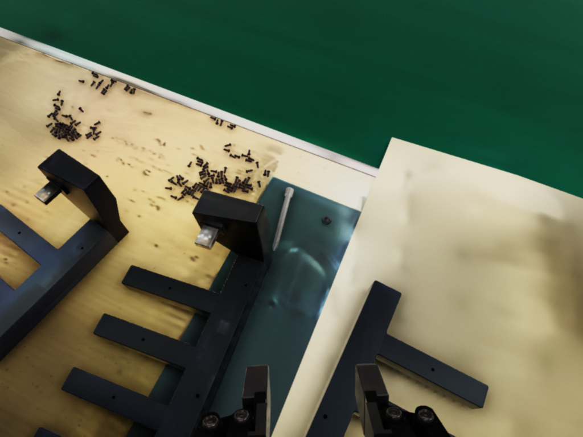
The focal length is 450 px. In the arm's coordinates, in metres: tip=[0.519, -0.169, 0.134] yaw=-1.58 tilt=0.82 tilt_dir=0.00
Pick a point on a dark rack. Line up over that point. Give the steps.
Dark rack: at (377, 304)
Where the gripper would land: (302, 415)
Error right in the picture ≈ 0.055 m
Error up in the picture ≈ 0.071 m
Picture right, in the arm's axes = (cos(yaw), sin(yaw)) = (cos(-1.58), sin(-1.58)) = (-0.009, -1.000)
Picture up, in the arm's axes = (-sin(yaw), cos(yaw)) = (1.000, -0.009)
Move = error right × picture right + error up × picture up = 0.055 × (-0.009, -1.000) + 0.071 × (1.000, -0.009) = (0.071, -0.056) m
Goal = tip + move = (0.519, -0.169) + (0.071, -0.056) = (0.590, -0.225) m
Length of the move = √(0.071² + (-0.056)²) = 0.090 m
Lined up before the move (within 0.02 m)? 0.090 ≥ 0.02, so no
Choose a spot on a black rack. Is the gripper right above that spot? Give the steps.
Black rack: at (71, 269)
Where the gripper would land: (302, 415)
Error right in the picture ≈ -0.171 m
Error up in the picture ≈ 0.103 m
Picture right, in the arm's axes = (cos(yaw), sin(yaw)) = (cos(-1.58), sin(-1.58)) = (-0.009, -1.000)
Picture up, in the arm's axes = (-sin(yaw), cos(yaw)) = (1.000, -0.009)
Move = error right × picture right + error up × picture up = -0.171 × (-0.009, -1.000) + 0.103 × (1.000, -0.009) = (0.105, 0.170) m
Goal = tip + move = (0.519, -0.169) + (0.105, 0.170) = (0.624, 0.001) m
Length of the move = √(0.105² + 0.170²) = 0.200 m
Lined up (within 0.02 m)? 0.200 ≥ 0.02, so no
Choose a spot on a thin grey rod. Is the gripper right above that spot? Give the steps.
Thin grey rod: at (283, 214)
Where the gripper would land: (302, 415)
Error right in the picture ≈ -0.010 m
Error up in the picture ≈ 0.156 m
Picture right, in the arm's axes = (cos(yaw), sin(yaw)) = (cos(-1.58), sin(-1.58)) = (-0.009, -1.000)
Picture up, in the arm's axes = (-sin(yaw), cos(yaw)) = (1.000, -0.009)
Move = error right × picture right + error up × picture up = -0.010 × (-0.009, -1.000) + 0.156 × (1.000, -0.009) = (0.156, 0.009) m
Goal = tip + move = (0.519, -0.169) + (0.156, 0.009) = (0.675, -0.160) m
Length of the move = √(0.156² + 0.009²) = 0.156 m
Lined up (within 0.02 m)? 0.156 ≥ 0.02, so no
